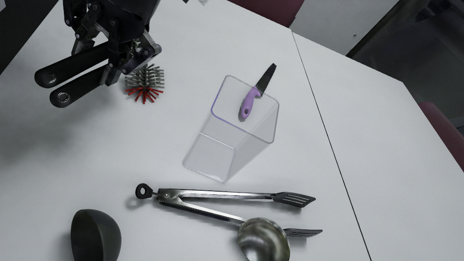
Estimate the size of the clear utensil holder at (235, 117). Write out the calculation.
Actual size ≈ 18.7 cm
Opposite edges: (212, 179), (259, 90)
Size in pixels = √((259 - 212)² + (179 - 90)²) = 101 px
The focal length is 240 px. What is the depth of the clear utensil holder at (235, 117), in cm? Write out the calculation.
Depth = focal length × actual size / size in pixels = 240 × 18.7 / 101 = 44.4 cm
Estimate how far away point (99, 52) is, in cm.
33.9
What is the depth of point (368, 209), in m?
0.613
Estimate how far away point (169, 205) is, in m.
0.389
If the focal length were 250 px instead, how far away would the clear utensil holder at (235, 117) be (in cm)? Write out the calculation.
Depth = focal length × actual size / size in pixels = 250 × 18.7 / 101 = 46.3 cm
